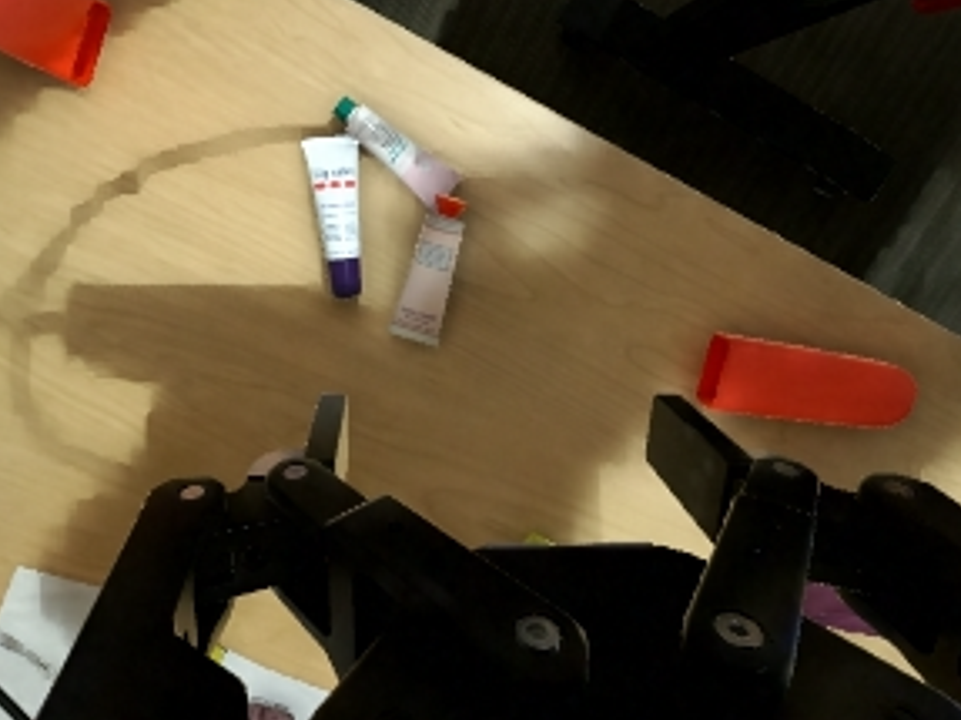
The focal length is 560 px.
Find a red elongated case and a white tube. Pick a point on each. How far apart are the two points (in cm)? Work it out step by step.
Red elongated case: pixel (728, 366), depth ≈ 29.8 cm
White tube: pixel (329, 165), depth ≈ 28.6 cm
Gap in the image plane ≈ 23.5 cm
Depth gap = 29.8 - 28.6 = 1.2 cm
Total distance = √(gap in the image plane² + depth gap²) = √(23.5² + 1.2²) = 23.5 cm
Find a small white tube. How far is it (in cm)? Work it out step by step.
Position in the image: (386, 138)
Edges: (341, 100), (447, 194)
Size in pixels = √((447 - 341)² + (194 - 100)²) = 142 px
True size ≈ 7.1 cm
Depth = focal length × true size / size in pixels = 560 × 7.1 / 142 = 28.0 cm
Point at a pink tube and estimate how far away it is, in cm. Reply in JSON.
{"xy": [420, 303], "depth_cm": 30.1}
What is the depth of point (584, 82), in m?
1.006
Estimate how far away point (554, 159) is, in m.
0.295
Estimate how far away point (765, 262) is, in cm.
30.7
